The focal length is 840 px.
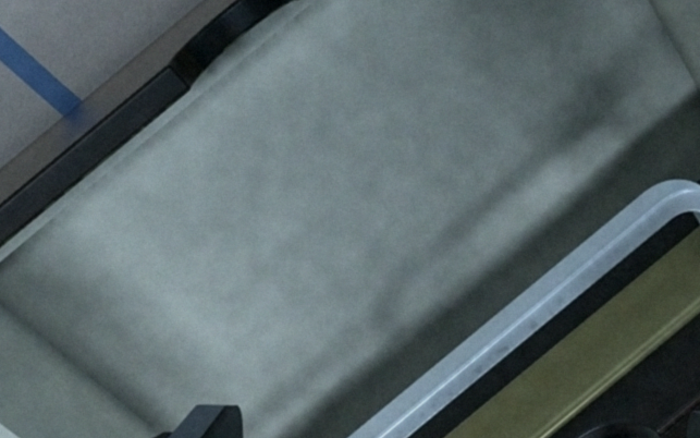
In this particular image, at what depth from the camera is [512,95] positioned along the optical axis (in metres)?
0.378

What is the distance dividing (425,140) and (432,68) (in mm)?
32

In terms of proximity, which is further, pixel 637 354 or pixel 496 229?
pixel 496 229

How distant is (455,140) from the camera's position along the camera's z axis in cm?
38.0

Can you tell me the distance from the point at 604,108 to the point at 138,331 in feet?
0.778

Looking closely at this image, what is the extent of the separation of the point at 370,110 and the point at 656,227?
6.11 inches

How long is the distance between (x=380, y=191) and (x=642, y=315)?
151 millimetres

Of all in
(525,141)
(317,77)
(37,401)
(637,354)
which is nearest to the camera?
(637,354)

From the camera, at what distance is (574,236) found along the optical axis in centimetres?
40.8

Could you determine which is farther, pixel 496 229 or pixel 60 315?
pixel 496 229

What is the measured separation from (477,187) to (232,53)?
0.476ft

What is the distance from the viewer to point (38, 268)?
366 mm

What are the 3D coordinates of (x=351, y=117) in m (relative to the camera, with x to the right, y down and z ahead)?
(0.001, -0.044, 0.369)

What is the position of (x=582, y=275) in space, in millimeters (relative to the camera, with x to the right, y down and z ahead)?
(71, 17, 250)

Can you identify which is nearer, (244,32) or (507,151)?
(244,32)

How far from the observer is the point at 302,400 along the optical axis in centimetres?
40.9

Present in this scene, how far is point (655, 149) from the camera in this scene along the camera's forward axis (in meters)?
0.401

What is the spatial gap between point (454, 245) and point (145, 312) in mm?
143

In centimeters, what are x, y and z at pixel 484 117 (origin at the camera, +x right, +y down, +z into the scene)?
(6.2, -4.7, 37.9)

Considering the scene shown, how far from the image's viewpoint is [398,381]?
0.415 metres

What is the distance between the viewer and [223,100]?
35.7 centimetres

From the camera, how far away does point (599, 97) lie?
386 mm

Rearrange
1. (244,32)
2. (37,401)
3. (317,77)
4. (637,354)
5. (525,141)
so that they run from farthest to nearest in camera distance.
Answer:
(525,141) > (317,77) > (37,401) > (244,32) > (637,354)
